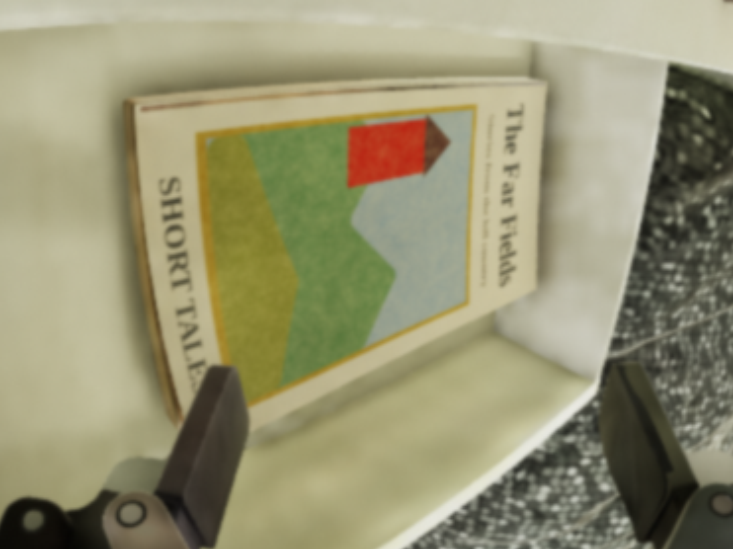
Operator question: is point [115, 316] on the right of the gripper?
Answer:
no
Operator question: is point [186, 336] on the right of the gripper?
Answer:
no
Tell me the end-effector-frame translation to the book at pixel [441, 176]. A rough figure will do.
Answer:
right by 1 cm, up by 1 cm, forward by 10 cm
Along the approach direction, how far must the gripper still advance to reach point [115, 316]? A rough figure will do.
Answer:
2 cm
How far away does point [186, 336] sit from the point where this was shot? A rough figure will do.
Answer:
14 cm
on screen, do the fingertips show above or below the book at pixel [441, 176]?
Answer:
below
